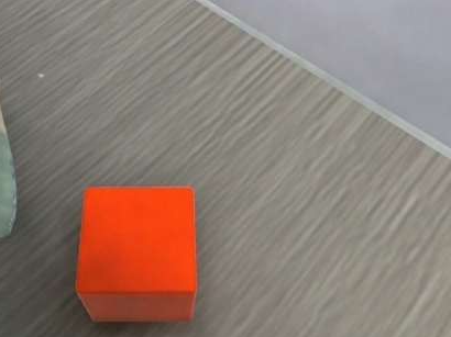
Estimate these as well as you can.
required jaw opening for the red-orange block - 25 mm
